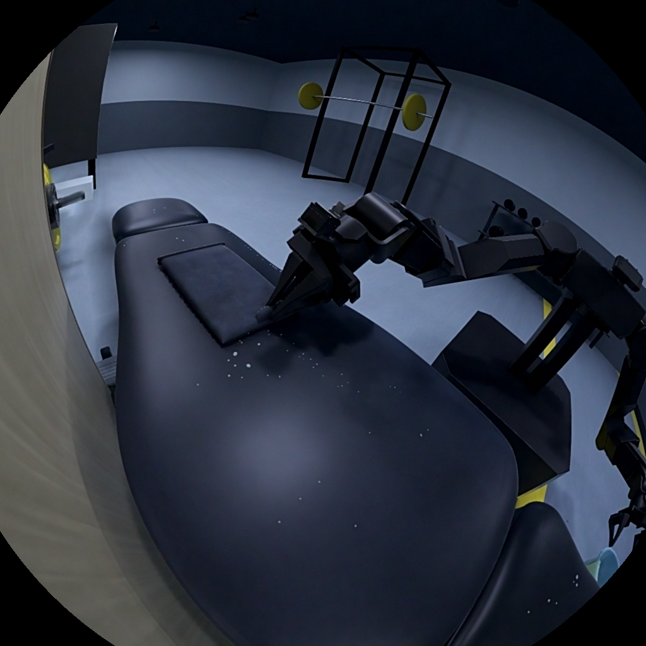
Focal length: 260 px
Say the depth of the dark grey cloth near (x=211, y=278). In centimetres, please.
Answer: 32.7
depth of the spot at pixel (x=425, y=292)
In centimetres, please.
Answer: 157.6
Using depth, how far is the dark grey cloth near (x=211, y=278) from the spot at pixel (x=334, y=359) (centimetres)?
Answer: 19.2
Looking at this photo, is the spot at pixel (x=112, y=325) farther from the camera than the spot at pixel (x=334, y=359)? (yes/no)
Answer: Yes.
